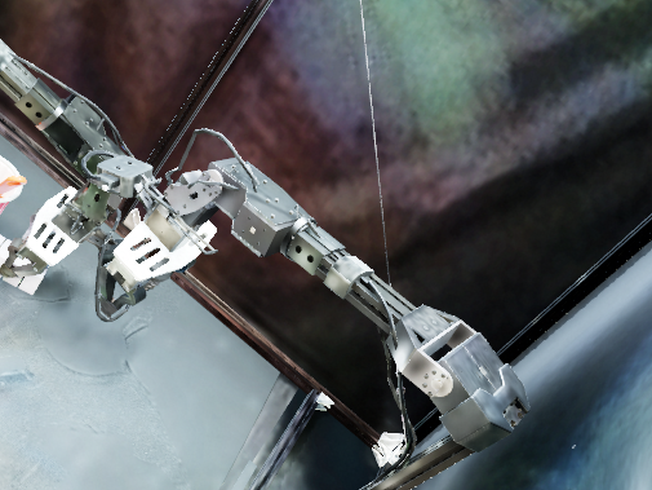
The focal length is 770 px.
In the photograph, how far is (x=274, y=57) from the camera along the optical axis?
3.639ft

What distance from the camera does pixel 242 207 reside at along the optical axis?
738 mm

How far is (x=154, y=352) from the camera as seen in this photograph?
114.3 centimetres

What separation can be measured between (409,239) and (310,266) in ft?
1.429

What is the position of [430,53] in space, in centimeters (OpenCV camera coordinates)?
(14.1, -25.7, 104.0)

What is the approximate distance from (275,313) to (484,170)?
1.383ft

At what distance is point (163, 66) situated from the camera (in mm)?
1168

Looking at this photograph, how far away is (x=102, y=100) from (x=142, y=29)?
13.9 centimetres

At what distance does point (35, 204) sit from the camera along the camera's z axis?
1210 mm

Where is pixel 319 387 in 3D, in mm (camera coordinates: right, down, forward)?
(-11, 237, 1288)

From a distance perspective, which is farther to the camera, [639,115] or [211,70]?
[211,70]

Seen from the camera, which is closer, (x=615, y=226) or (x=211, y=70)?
(x=615, y=226)

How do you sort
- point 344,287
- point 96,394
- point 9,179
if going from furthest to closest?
1. point 96,394
2. point 9,179
3. point 344,287

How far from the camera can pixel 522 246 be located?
1101 millimetres

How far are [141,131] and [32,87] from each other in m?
0.322

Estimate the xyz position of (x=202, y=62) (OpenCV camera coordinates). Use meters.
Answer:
(-0.183, -0.269, 1.146)

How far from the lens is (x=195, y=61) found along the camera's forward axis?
1.149 metres

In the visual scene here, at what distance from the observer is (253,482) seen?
3.527ft

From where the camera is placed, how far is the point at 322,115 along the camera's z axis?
1120 mm

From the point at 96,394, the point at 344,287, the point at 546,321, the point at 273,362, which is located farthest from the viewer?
the point at 273,362

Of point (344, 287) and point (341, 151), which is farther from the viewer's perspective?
point (341, 151)

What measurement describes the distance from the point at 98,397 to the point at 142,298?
0.834 ft

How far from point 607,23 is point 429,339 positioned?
0.521m
